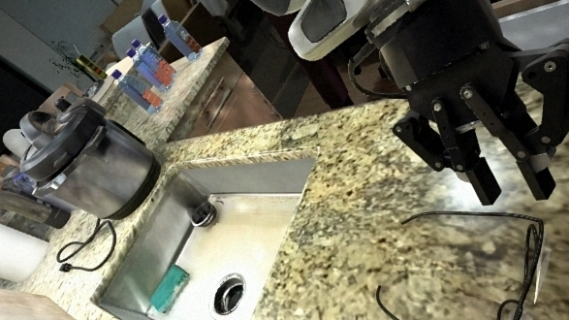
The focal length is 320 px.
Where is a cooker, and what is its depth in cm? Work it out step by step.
Position in the image: (57, 143)
Endpoints: (20, 164), (87, 97)
Apparent size = √((87 − 20)² + (164 − 97)²) = 95 px
Actual size ≈ 21.5 cm
Distance = focal length × actual size ÷ apparent size = 320 × 21.5 ÷ 95 = 72.4 cm
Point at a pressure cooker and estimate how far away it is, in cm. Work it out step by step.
Position in the image: (108, 175)
Endpoints: (74, 205), (144, 141)
Apparent size = √((144 − 74)² + (205 − 141)²) = 95 px
Actual size ≈ 25.0 cm
Distance = focal length × actual size ÷ apparent size = 320 × 25.0 ÷ 95 = 84.2 cm
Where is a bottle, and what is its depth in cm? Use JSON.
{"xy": [132, 81], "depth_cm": 115.3}
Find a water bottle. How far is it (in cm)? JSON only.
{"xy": [188, 51], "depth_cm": 129.8}
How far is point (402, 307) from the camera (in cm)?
34.3
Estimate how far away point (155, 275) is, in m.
0.87
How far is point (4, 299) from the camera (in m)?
0.71
